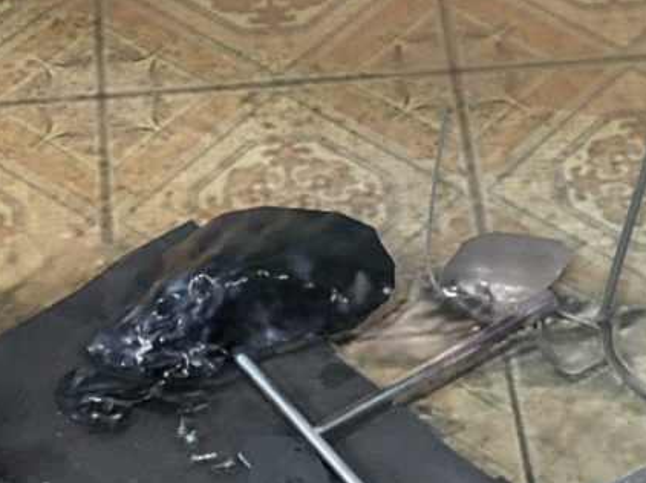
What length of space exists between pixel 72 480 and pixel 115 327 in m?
0.14

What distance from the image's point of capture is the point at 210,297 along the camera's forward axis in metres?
2.04

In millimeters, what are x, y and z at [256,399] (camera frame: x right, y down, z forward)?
(-50, 119, 2045)

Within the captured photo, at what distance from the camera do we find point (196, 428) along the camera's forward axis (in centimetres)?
202.5

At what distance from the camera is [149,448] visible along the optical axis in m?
2.01

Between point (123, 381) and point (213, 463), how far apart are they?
0.10 metres

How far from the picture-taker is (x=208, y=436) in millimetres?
2020

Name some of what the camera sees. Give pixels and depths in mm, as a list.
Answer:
- grey slotted cover [300, 473]: 1987 mm
- black plastic bag [230, 259]: 2061 mm

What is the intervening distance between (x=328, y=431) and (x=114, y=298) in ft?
0.74

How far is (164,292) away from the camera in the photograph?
81.00 inches

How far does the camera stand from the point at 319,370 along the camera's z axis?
6.772 feet

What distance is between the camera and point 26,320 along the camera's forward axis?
2105 millimetres

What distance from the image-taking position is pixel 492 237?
2160mm

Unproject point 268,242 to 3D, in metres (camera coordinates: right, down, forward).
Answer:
(-0.042, 0.001, 2.089)
